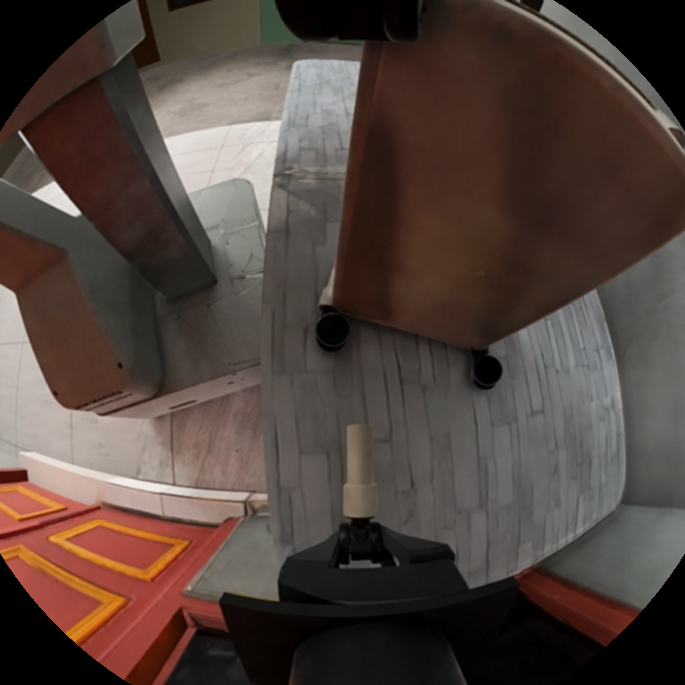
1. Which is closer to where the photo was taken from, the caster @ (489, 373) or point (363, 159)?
Point (363, 159).
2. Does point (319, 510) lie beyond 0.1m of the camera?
Yes.
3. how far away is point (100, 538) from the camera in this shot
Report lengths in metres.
Approx. 0.316m.
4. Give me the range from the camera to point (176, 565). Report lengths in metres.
Approx. 0.318m.
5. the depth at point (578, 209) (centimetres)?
Approx. 7.4cm.
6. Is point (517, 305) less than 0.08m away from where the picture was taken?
No.
